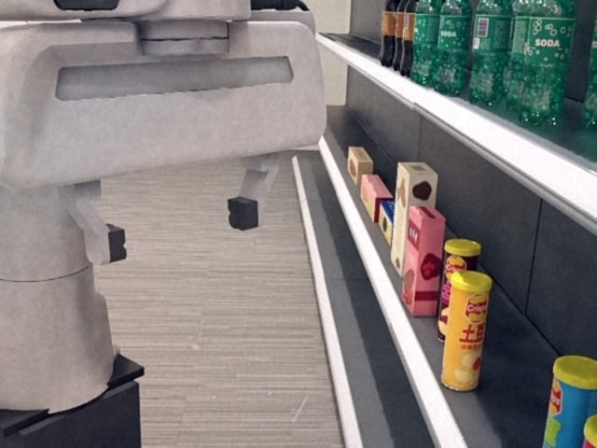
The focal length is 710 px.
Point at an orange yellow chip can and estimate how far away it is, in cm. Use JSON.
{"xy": [466, 371], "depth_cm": 128.1}
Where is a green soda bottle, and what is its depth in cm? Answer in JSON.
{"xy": [487, 66], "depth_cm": 132.1}
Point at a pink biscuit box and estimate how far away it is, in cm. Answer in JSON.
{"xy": [424, 283], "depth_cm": 160.1}
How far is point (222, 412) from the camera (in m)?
2.20
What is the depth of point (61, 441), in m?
0.73
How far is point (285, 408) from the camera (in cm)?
223.0
